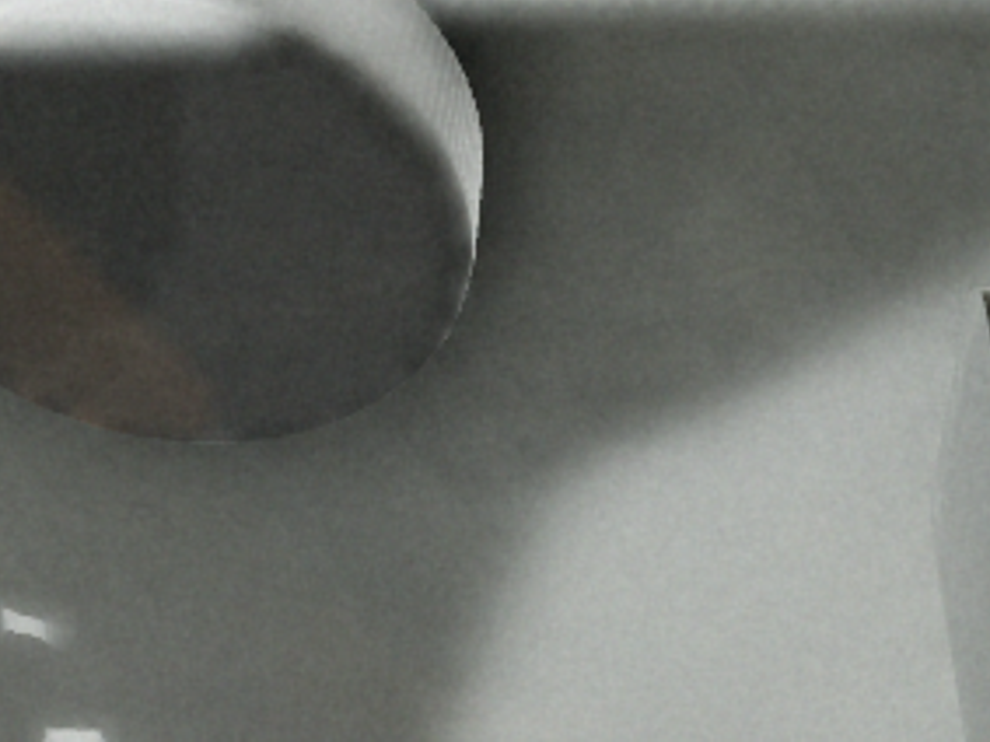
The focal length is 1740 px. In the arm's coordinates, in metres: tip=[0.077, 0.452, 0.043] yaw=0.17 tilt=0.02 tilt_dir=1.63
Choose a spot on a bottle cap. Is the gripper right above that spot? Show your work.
Bottle cap: pixel (236, 211)
Going straight down, the gripper lands at: (360, 222)
Error right in the picture ≈ -0.009 m
Error up in the picture ≈ 0.002 m
Picture right, in the arm's axes = (cos(yaw), sin(yaw)) = (cos(0.17), sin(0.17)) = (0.986, 0.169)
Picture up, in the arm's axes = (-sin(yaw), cos(yaw)) = (-0.169, 0.986)
Move = error right * picture right + error up * picture up = -0.009 * (0.986, 0.169) + 0.002 * (-0.169, 0.986) = (-0.009, 0.000) m
New position = tip + move = (0.077, 0.452) + (-0.009, 0.000) = (0.068, 0.452) m
Length of the move = sqrt((-0.009)^2 + 0.000^2) = 0.009 m
Lined up (within 0.02 m)? 0.009 < 0.02, so yes
